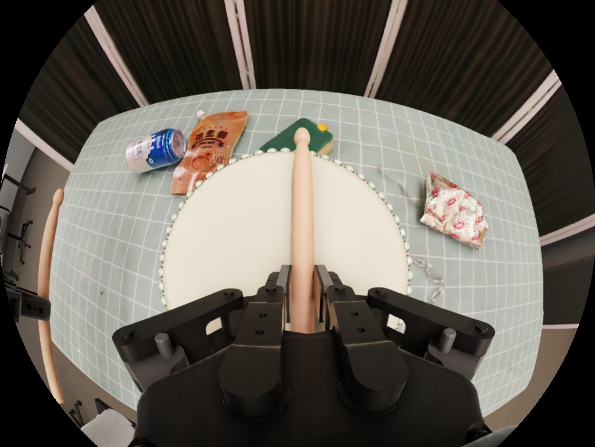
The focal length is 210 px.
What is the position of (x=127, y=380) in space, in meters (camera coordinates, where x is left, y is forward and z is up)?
(0.312, 0.205, -0.287)

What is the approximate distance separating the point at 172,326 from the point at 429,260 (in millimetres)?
336

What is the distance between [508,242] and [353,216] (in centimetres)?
44.2

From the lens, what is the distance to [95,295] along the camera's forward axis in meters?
0.252

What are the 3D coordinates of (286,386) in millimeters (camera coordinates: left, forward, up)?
(3, 36, -36)

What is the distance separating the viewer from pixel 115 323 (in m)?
0.238

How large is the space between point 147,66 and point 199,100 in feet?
1.598

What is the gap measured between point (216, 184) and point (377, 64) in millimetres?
697

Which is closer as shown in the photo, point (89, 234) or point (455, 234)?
point (455, 234)

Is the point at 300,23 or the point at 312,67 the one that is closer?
the point at 300,23

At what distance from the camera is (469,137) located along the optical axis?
36.5 cm

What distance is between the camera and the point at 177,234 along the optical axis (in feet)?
0.484

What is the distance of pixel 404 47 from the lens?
1.368 feet

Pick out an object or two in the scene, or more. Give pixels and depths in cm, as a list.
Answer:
- shiny foil packet (442, 198): 26.2 cm
- wooden drumstick (300, 308): 12.0 cm
- clear plastic chain (432, 278): 25.6 cm

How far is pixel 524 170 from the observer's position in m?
0.375

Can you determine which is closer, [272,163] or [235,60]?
[272,163]

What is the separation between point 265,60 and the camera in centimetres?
59.2

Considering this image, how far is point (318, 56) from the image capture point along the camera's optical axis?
0.531 meters
